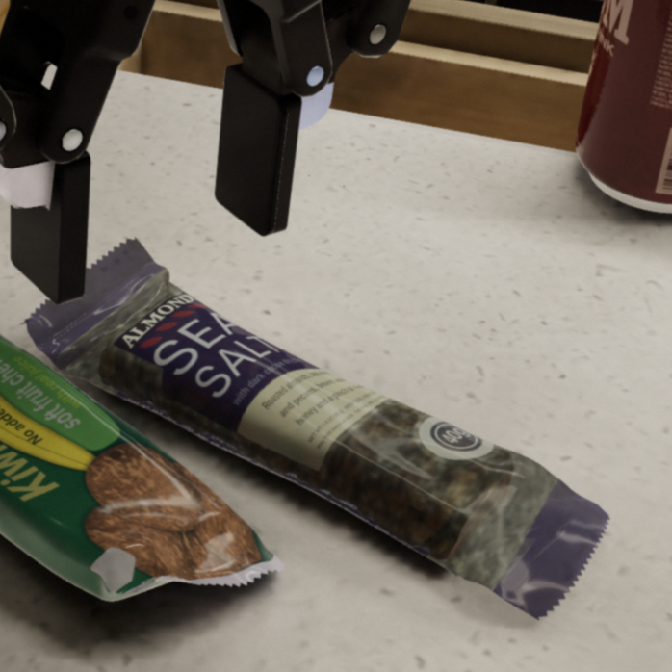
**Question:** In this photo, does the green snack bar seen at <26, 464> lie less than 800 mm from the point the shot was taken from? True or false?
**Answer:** true

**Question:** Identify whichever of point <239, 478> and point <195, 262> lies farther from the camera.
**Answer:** point <195, 262>

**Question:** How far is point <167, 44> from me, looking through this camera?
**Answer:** 762 mm

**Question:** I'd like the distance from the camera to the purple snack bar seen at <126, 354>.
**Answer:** 413 mm

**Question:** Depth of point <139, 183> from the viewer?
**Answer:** 509 mm

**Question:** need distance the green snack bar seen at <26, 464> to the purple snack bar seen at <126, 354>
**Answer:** 57 mm

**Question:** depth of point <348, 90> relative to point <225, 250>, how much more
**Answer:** 272 mm

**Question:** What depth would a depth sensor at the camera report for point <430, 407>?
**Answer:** 430 mm

